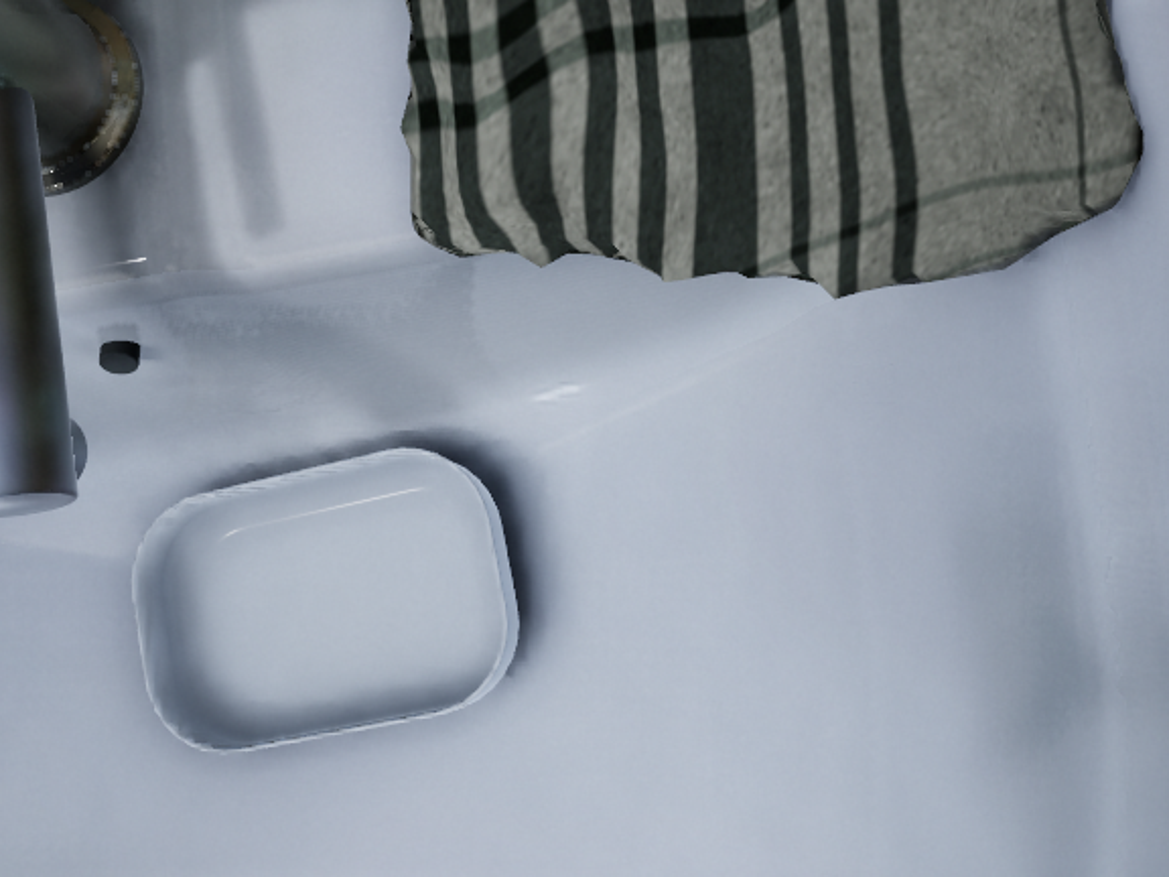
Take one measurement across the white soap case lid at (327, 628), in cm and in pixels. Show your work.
Physical size ≈ 8.2 cm
Edges: (299, 471), (347, 732)
Apparent size = √((347 - 299)² + (732 - 471)²) = 265 px
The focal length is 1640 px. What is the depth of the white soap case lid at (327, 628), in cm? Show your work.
Distance from the camera = focal length × physical size / apparent size = 1640 × 8.2 / 265 = 50.7 cm
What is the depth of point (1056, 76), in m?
0.36
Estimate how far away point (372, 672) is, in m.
0.51
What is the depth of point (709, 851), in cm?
46.1
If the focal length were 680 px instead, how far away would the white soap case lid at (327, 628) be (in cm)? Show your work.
Distance from the camera = focal length × physical size / apparent size = 680 × 8.2 / 265 = 21.0 cm
